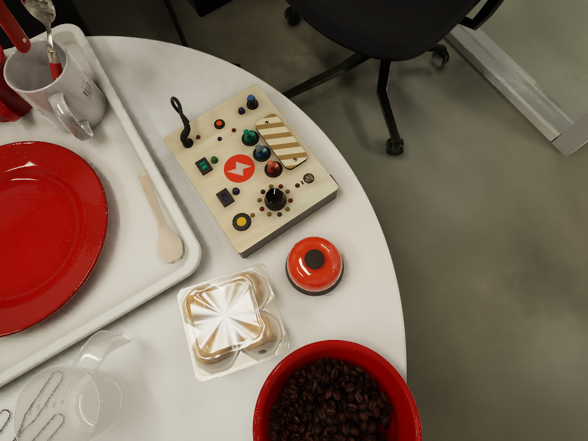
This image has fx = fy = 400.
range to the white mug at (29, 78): 53.0 centimetres
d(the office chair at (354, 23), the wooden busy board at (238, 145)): 59.2 centimetres
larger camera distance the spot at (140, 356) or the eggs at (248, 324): the spot at (140, 356)
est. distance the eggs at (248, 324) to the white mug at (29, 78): 44.2 centimetres
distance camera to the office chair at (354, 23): 93.6 centimetres
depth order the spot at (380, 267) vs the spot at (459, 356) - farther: the spot at (459, 356)
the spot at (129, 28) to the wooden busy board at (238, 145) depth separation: 105.8 centimetres
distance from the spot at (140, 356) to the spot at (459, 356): 95.4 centimetres
